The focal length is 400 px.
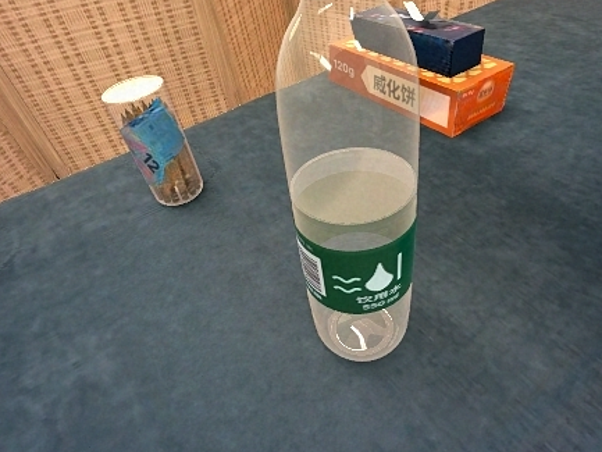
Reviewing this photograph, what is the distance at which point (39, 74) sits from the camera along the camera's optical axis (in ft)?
3.089

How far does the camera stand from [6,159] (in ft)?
3.201

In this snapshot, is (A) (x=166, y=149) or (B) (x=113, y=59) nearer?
(A) (x=166, y=149)

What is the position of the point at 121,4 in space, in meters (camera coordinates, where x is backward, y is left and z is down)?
(-0.903, 0.394, -0.487)

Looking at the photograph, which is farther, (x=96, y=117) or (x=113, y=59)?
(x=96, y=117)

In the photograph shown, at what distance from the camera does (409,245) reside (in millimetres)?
200

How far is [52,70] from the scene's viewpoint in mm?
943

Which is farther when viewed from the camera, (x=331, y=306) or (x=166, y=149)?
(x=166, y=149)

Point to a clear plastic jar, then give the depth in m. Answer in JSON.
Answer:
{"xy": [174, 175], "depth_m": 0.402}

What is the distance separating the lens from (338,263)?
194mm

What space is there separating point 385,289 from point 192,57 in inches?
38.35

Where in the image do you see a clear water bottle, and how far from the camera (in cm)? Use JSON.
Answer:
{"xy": [367, 54], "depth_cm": 13.5}

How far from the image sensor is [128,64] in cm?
98.2

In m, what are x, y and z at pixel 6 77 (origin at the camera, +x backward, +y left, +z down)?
(-0.923, 0.659, -0.332)

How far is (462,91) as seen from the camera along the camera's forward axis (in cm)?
41.2

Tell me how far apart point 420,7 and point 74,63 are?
0.880 metres

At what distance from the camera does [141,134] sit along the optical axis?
36.6 centimetres

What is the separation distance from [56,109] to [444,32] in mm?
941

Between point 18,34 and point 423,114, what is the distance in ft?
2.957
